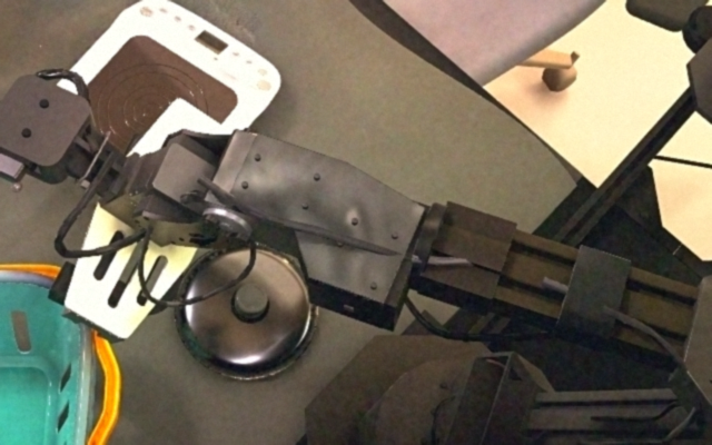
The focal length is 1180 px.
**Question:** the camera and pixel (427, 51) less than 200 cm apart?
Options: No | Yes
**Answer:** Yes

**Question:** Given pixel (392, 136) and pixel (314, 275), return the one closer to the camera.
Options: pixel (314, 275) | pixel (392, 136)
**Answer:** pixel (314, 275)

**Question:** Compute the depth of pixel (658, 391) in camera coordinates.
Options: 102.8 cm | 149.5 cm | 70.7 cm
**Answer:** 70.7 cm

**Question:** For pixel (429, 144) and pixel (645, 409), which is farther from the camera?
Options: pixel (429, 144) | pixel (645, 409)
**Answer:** pixel (429, 144)

